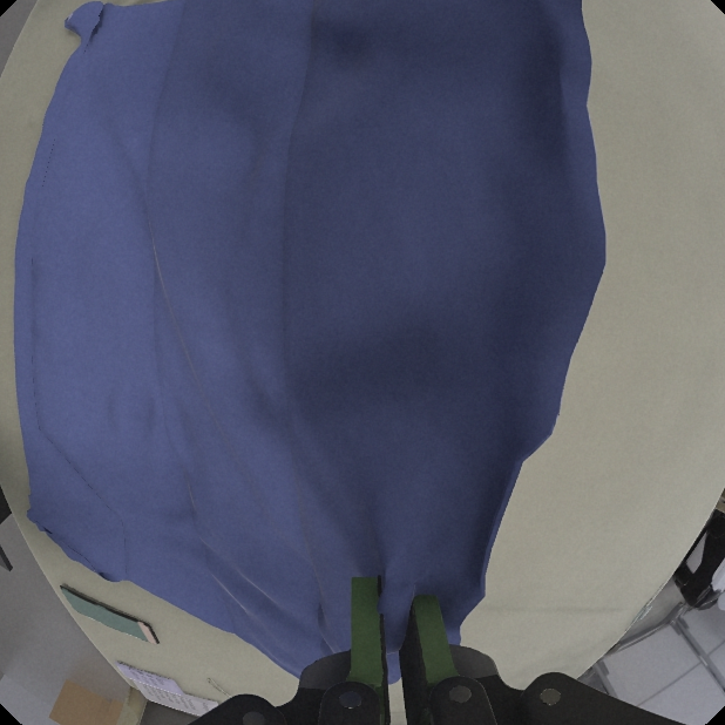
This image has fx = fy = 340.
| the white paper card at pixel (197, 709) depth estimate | 0.425 meters |
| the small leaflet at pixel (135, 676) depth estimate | 0.390 meters |
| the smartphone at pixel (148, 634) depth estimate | 0.332 meters |
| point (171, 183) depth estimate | 0.173 meters |
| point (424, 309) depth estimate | 0.086 meters |
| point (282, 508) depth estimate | 0.185 meters |
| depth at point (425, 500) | 0.084 meters |
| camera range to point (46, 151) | 0.168 meters |
